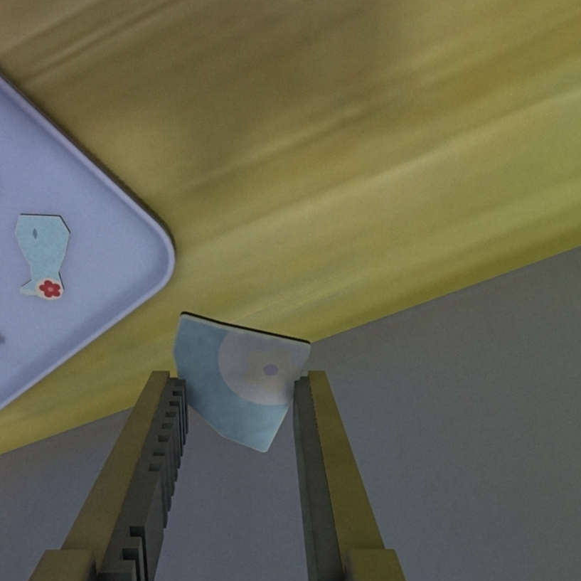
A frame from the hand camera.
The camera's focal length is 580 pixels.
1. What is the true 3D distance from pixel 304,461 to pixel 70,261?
10.9 inches
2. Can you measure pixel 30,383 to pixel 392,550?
14.0 inches
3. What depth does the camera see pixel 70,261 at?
13.0 inches
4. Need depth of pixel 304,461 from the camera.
3.6 inches
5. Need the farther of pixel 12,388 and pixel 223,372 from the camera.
pixel 12,388
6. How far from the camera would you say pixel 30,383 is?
14.6 inches
